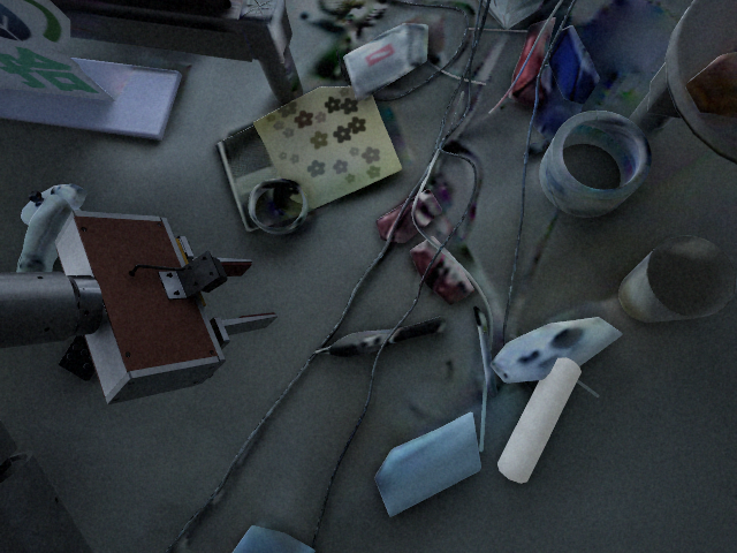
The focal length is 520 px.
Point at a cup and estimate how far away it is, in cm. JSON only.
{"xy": [682, 293], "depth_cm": 53.5}
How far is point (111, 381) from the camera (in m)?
0.39
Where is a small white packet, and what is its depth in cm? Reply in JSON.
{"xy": [407, 47], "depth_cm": 62.9}
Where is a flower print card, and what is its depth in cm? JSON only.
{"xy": [344, 160], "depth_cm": 60.6}
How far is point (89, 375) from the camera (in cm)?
56.0
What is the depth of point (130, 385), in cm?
38.2
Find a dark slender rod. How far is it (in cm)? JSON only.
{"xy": [348, 348], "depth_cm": 54.4}
